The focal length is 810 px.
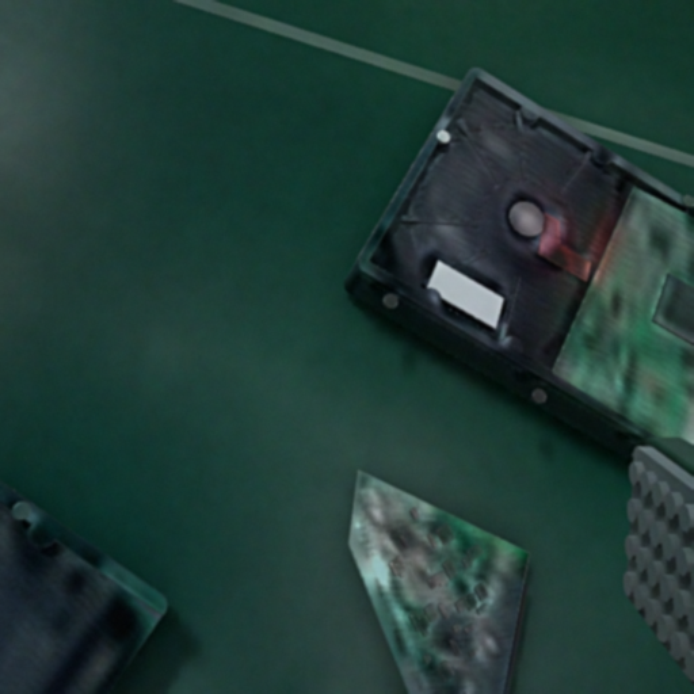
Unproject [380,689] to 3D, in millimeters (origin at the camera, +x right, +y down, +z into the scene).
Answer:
(11, 111, 261)

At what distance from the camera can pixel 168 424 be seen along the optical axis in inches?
10.60

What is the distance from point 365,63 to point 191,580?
0.212 meters

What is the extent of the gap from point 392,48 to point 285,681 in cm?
24.7

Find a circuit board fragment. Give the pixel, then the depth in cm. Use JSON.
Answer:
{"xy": [469, 632], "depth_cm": 26.5}

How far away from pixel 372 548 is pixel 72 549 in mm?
96

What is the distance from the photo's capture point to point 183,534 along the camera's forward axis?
10.24 inches

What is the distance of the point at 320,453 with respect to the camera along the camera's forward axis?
0.914 ft

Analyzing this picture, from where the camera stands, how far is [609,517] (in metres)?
0.298

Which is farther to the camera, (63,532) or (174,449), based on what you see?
(174,449)

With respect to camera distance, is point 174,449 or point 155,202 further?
point 155,202

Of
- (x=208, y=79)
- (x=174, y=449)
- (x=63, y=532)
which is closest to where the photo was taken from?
(x=63, y=532)

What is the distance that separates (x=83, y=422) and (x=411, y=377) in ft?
0.377

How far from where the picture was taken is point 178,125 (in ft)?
0.990

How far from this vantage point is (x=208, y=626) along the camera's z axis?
254mm

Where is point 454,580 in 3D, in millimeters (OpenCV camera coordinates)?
(36, 79, 271)

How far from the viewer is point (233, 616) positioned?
0.257m

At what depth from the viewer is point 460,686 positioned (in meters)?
0.260
